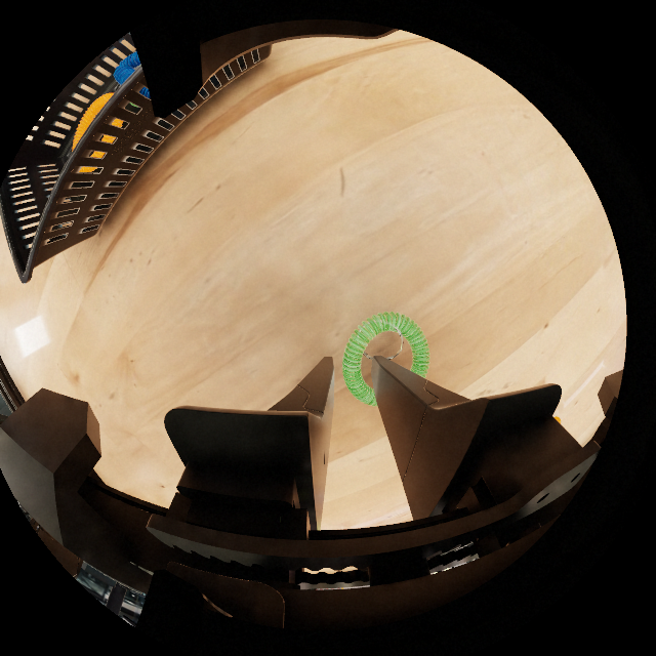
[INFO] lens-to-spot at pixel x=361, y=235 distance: 100 mm
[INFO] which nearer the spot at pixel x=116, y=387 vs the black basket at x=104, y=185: the black basket at x=104, y=185
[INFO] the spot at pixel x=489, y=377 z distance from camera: 129 mm
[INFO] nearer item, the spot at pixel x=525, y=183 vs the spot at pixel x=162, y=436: the spot at pixel x=525, y=183
